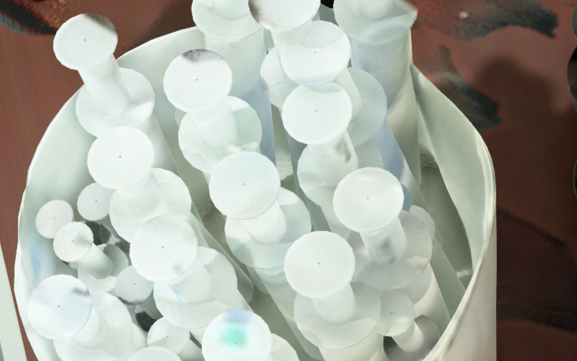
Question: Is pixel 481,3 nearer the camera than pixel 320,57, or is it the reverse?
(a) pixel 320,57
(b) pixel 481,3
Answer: a

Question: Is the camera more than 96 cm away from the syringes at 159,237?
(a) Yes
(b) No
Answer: b

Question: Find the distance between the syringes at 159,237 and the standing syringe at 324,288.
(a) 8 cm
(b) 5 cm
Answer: b

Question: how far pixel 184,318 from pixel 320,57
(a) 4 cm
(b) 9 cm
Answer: b

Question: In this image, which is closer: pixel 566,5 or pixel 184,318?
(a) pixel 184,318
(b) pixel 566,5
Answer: a

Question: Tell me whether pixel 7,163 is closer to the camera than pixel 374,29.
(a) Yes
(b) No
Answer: b

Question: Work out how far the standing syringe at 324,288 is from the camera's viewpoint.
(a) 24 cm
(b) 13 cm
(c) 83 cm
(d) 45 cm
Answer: d

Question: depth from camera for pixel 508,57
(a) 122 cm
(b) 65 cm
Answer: b

